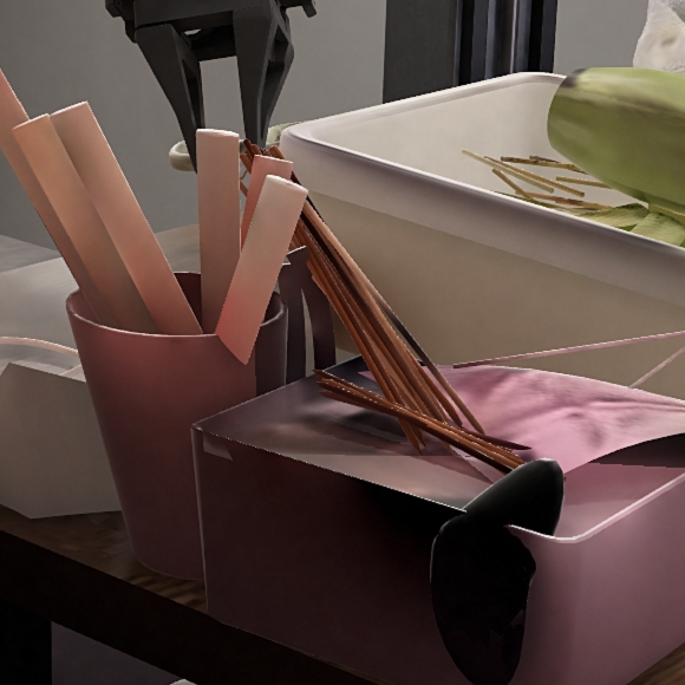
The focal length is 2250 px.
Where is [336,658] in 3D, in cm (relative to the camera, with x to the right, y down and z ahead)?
(-0.2, 11.7, 83.4)

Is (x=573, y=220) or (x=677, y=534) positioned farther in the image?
(x=573, y=220)

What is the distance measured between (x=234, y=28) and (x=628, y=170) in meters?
0.219

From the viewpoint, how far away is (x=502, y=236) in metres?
1.030

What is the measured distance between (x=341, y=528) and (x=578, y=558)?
9.7cm

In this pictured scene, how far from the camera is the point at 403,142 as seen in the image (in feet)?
3.877

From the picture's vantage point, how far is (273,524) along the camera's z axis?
835 millimetres

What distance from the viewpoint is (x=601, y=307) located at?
1021mm

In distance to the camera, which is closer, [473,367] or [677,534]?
[677,534]

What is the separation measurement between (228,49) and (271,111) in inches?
1.80

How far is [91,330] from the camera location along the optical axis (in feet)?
2.894

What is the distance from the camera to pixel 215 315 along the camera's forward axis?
0.895 meters

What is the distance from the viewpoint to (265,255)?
32.57 inches

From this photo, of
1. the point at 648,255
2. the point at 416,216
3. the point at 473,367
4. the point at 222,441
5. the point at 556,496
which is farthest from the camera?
the point at 416,216

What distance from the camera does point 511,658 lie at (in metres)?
0.771

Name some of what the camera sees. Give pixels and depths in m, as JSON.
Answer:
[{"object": "wooden skewers", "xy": [345, 285], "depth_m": 0.905}, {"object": "whole green gourd", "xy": [644, 126], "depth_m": 1.056}]

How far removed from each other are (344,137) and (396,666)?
393 millimetres

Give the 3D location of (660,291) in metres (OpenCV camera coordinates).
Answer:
(0.139, -0.022, 0.983)
